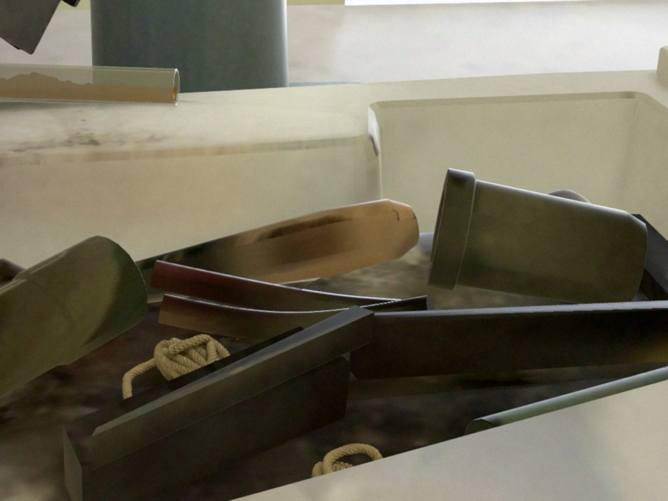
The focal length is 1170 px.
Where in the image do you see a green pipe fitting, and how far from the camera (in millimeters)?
(546, 266), 526 millimeters

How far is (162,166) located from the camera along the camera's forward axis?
0.54 m

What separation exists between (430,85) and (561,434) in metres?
0.33

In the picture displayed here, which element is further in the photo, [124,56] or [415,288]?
[124,56]

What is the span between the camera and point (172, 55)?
0.98 metres

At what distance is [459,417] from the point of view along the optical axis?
1.510ft

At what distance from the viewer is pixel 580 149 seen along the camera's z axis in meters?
0.64

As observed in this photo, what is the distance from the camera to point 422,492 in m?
0.31

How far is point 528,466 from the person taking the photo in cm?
32.4

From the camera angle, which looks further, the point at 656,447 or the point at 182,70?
the point at 182,70

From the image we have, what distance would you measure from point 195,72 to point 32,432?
0.58 meters

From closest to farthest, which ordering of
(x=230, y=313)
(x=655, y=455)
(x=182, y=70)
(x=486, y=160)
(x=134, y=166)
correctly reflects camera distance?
(x=655, y=455) → (x=230, y=313) → (x=134, y=166) → (x=486, y=160) → (x=182, y=70)

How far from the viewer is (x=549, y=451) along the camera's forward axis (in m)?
0.33

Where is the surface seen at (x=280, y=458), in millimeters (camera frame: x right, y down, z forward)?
(-20, 77, 432)

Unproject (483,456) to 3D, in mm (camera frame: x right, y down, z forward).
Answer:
(42, 58, 327)

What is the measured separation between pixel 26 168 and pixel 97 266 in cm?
8.1

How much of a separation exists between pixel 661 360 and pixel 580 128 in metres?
0.18

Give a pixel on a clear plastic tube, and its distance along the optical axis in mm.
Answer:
(26, 78), 587 mm

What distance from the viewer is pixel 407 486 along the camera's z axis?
0.32 metres
